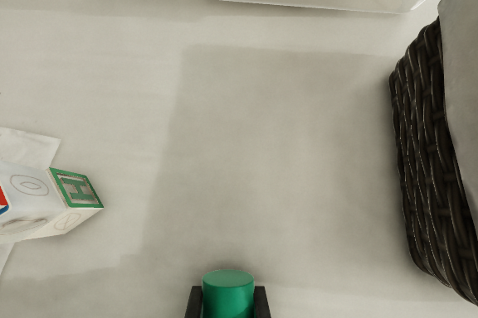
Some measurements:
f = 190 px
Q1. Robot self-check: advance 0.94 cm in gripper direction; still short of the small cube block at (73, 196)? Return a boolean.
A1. True

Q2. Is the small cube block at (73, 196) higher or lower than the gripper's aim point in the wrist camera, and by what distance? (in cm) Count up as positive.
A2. +5.2

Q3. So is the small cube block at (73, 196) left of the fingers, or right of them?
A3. left

